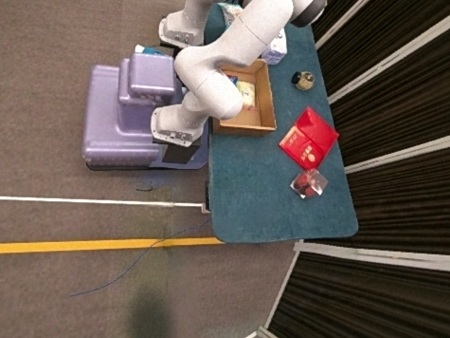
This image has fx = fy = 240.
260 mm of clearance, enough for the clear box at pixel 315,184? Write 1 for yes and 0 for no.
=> 1
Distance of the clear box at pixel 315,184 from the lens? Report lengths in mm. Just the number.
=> 1002
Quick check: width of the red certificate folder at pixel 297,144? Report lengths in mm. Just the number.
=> 223
